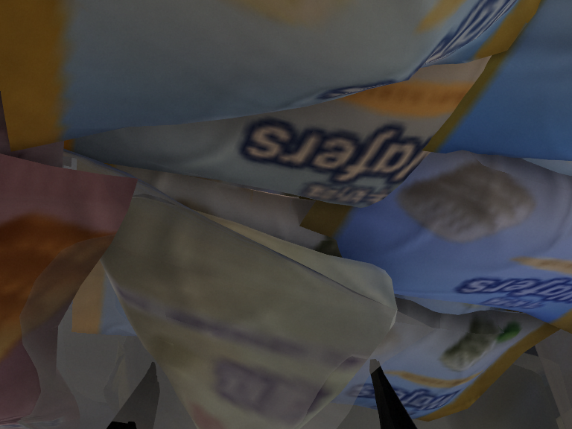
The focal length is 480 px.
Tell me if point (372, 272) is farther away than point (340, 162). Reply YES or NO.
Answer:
YES
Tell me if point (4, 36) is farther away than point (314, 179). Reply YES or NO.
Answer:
NO
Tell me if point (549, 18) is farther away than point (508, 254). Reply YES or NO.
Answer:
NO
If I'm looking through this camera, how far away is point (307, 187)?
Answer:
Somewhere near 11.6 cm.
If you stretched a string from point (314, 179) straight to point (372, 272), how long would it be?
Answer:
I'd say 3.3 cm.
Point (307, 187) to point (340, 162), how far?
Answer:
Just about 1.2 cm.
